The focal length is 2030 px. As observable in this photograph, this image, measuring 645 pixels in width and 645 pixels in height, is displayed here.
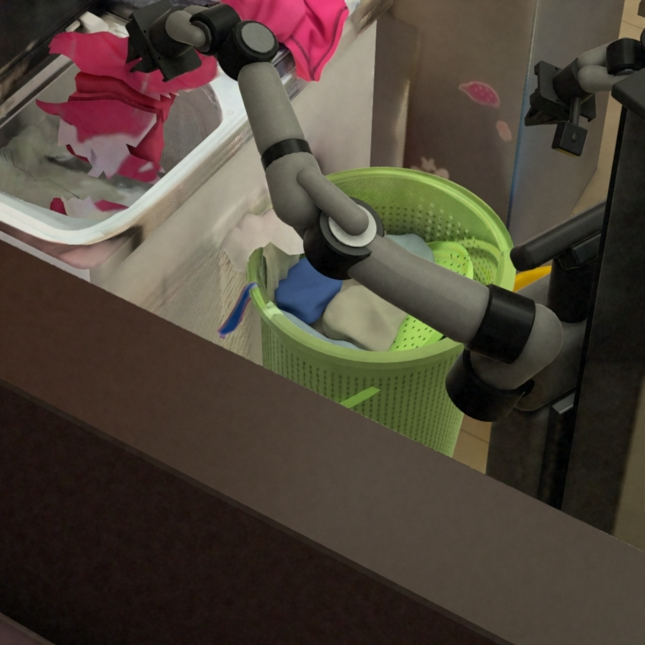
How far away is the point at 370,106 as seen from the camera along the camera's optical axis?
3.249 metres

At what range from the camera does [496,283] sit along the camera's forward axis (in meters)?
3.048

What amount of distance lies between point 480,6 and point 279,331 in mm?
677

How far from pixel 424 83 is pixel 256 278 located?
583mm

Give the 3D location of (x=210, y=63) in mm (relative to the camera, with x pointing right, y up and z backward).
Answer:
(-157, 364, -2850)

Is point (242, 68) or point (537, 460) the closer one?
point (242, 68)

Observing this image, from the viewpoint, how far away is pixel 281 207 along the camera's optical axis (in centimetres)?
249.5

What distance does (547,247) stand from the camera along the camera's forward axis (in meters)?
2.529

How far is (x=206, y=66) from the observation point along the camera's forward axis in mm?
2851

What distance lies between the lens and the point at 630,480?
264.4 cm

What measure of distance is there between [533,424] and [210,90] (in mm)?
691

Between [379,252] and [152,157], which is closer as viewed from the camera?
[379,252]

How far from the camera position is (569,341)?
8.620 feet

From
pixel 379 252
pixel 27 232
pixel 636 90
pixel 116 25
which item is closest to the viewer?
pixel 636 90

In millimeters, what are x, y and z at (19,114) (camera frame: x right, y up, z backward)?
(-462, 317, -3097)

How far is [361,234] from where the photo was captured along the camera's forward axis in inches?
97.71

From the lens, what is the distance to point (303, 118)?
3.056m

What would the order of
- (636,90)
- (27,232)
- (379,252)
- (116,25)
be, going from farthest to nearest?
(116,25)
(27,232)
(379,252)
(636,90)

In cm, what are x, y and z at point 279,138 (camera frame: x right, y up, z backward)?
(-5.3, 22.8, -252.1)

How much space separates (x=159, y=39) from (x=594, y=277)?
0.659m

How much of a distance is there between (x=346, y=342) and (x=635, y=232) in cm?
74.4

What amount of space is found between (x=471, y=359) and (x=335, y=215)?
266 millimetres

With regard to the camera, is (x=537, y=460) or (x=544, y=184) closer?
(x=537, y=460)
